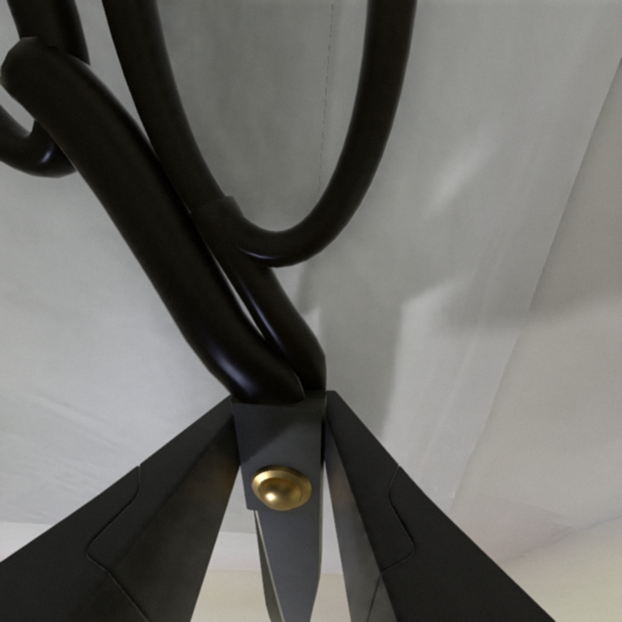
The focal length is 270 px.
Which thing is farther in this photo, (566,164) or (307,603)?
(307,603)

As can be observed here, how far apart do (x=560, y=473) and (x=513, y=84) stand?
7.88 inches

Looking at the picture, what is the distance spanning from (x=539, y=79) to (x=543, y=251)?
0.05m

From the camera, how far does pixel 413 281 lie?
0.329 ft

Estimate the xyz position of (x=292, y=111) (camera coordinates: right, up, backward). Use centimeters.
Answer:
(-0.5, 5.7, -7.7)

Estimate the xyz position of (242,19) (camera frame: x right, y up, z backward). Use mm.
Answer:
(-17, 74, -69)

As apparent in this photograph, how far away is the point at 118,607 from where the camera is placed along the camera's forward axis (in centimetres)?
3.5

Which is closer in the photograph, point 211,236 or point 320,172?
point 211,236

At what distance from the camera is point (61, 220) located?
0.295 ft

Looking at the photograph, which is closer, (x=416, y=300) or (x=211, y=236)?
(x=211, y=236)

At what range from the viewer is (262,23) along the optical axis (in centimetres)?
6.9

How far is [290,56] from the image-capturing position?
7.2 centimetres

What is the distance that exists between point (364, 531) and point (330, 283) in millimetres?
74

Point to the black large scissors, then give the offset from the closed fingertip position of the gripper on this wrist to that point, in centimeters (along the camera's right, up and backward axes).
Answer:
(173, 181), offset (-1.9, 5.2, 3.8)

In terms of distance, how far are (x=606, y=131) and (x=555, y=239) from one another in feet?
0.11

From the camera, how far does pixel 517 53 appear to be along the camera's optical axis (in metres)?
0.07

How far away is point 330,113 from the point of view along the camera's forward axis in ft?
0.26

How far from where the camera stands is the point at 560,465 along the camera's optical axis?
15.6cm
